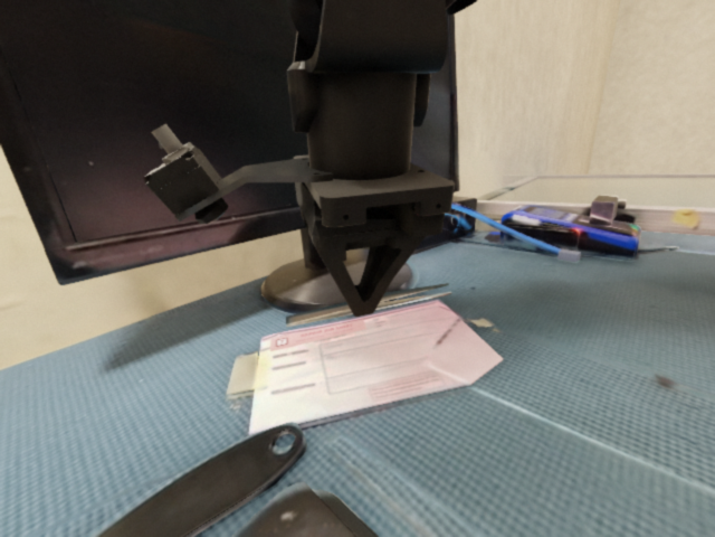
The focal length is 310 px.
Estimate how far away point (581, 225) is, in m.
0.379
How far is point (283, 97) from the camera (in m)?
0.266
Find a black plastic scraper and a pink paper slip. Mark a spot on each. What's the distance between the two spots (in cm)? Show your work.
Black plastic scraper: at (205, 480), depth ≈ 13.6 cm
Pink paper slip: at (351, 377), depth ≈ 19.6 cm
Difference in the image plane ≈ 6.8 cm
Depth difference = 19.6 - 13.6 = 6.0 cm
Straight-line distance = sqrt(difference in the image plane^2 + depth difference^2) = sqrt(6.8^2 + 6.0^2) = 9.1 cm
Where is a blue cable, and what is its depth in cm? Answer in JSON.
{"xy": [566, 254], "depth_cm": 36.7}
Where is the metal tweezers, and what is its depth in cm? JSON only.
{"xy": [303, 318], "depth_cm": 21.2}
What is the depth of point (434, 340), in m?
0.228
